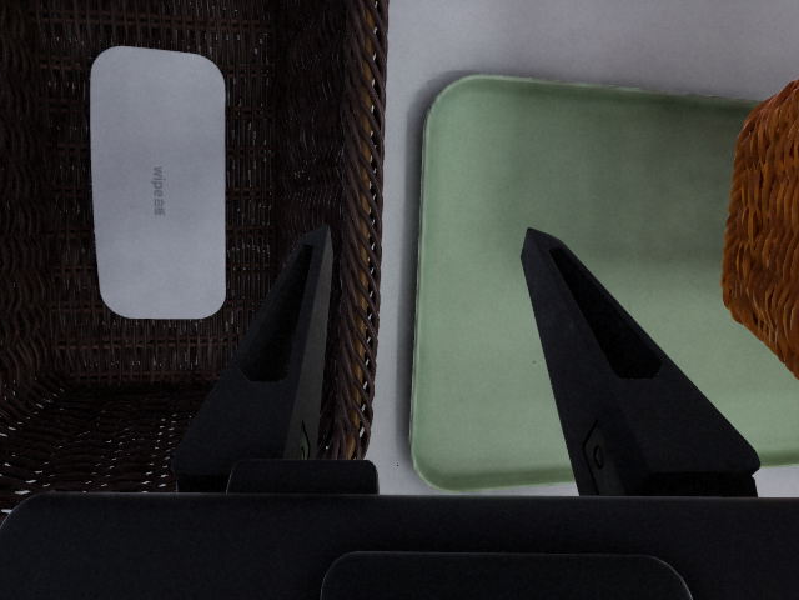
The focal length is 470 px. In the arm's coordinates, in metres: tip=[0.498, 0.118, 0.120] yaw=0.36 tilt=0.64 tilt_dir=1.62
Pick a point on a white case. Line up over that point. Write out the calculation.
White case: at (157, 94)
Spot straight below the gripper: (377, 235)
Offset right in the picture: about -0.094 m
Offset up in the picture: about 0.066 m
Picture right, in the arm's axes = (cos(yaw), sin(yaw)) = (cos(0.36), sin(0.36)) = (0.936, 0.352)
Picture up, in the arm's axes = (-sin(yaw), cos(yaw)) = (-0.352, 0.936)
Move = offset right * picture right + offset up * picture up = -0.094 * (0.936, 0.352) + 0.066 * (-0.352, 0.936) = (-0.111, 0.029) m
New position = tip + move = (0.498, 0.118) + (-0.111, 0.029) = (0.387, 0.147) m
Length of the move = sqrt((-0.111)^2 + 0.029^2) = 0.115 m
Lined up already (within 0.02 m)? 0.115 >= 0.02, so no
